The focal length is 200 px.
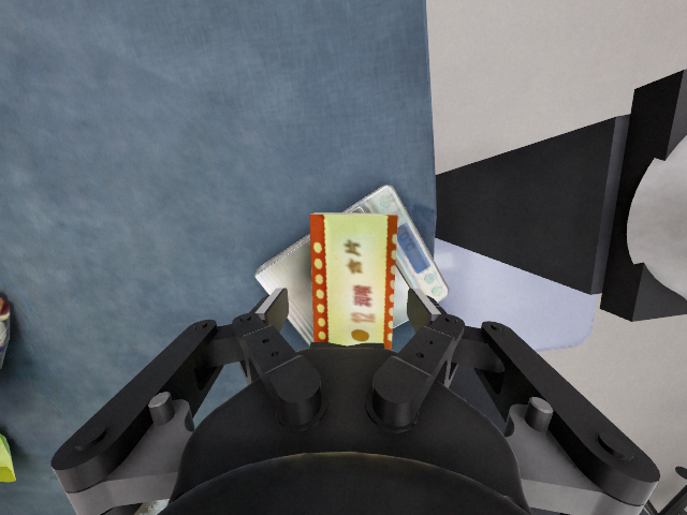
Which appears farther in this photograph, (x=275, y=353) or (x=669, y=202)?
(x=669, y=202)

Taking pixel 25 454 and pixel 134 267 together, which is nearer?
pixel 134 267

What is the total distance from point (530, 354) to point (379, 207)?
110 mm

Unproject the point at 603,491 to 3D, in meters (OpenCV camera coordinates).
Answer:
(0.058, 0.053, 0.046)

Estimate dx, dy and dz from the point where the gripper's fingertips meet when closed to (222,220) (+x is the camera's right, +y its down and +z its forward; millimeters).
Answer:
(-99, -59, 11)

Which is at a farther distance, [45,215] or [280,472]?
[45,215]

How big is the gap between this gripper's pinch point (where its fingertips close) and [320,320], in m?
0.027

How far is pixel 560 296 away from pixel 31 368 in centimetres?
102.1

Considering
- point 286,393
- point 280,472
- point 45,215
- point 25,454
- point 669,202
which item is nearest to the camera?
point 280,472

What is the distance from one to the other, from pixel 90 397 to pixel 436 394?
0.338 meters

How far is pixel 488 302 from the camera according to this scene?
60.2 cm

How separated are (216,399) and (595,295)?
3.108ft

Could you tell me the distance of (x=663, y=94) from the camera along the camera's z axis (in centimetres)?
13.0

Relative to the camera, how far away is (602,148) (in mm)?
156

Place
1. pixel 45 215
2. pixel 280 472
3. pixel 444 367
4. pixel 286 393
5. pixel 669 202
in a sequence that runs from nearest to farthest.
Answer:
1. pixel 280 472
2. pixel 286 393
3. pixel 444 367
4. pixel 669 202
5. pixel 45 215

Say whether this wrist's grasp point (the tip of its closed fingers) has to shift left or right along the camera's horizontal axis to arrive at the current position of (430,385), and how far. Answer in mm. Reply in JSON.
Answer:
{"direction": "right", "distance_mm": 24}

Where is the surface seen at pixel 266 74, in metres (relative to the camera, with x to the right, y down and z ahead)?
(-0.052, -0.124, 0.139)

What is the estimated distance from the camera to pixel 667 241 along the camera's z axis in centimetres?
13.5

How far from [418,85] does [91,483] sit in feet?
0.728

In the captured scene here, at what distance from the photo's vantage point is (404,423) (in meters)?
0.052

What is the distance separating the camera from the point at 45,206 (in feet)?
0.530

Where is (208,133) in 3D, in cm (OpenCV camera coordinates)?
(-9.7, -9.0, 14.8)

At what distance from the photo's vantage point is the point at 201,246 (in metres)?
0.169

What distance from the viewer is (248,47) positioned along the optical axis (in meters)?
0.135

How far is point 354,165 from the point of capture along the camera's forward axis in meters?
0.153

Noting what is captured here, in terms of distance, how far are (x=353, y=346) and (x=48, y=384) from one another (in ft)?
1.103

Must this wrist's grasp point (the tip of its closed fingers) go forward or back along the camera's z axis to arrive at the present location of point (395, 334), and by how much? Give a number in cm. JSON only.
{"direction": "forward", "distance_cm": 3.6}
